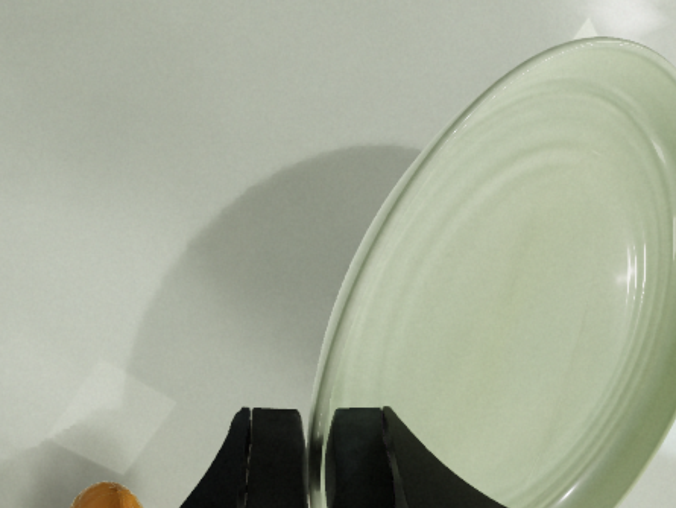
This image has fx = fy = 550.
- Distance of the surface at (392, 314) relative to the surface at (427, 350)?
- 2 centimeters.
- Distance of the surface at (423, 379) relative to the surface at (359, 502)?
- 7 centimeters.
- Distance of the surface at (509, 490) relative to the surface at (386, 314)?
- 11 centimeters.
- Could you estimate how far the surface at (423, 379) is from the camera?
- 15 centimeters.
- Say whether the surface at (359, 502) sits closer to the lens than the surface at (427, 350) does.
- Yep.
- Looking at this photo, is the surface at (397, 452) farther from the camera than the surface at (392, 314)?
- Nope.
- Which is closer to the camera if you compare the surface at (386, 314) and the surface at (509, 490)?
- The surface at (386, 314).
